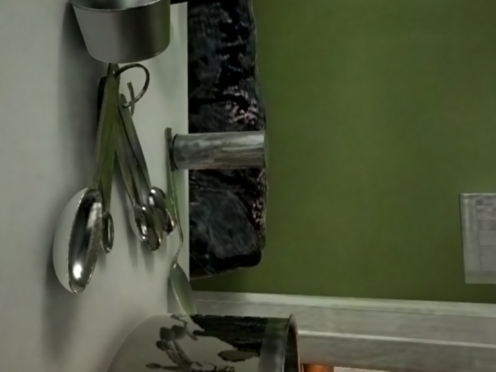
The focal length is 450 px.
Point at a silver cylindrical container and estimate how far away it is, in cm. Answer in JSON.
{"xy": [227, 148], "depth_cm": 37.8}
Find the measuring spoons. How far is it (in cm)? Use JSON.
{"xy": [73, 245], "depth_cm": 23.1}
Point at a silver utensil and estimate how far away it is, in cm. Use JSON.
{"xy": [178, 272], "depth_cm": 39.0}
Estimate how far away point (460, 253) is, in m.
0.892
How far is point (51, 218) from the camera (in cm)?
21.9
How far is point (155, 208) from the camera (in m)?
0.336
